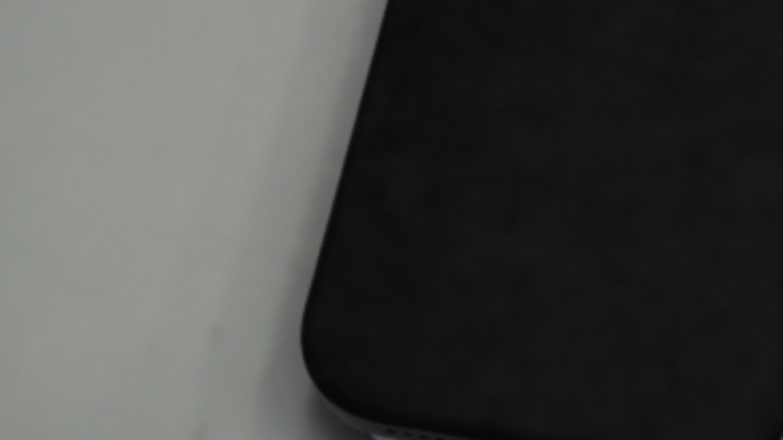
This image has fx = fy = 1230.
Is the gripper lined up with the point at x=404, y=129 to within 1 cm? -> no
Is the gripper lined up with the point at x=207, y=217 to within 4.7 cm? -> no
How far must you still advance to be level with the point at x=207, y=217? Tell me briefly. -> 7.7 cm in the pointing direction.
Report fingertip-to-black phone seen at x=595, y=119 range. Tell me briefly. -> 7.4 cm from the fingertips.
